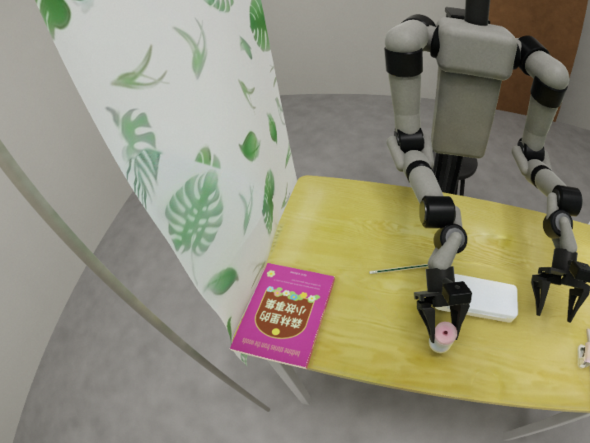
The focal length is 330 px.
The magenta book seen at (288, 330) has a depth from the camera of 72.3 cm.
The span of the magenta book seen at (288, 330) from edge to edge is 18.0 cm.
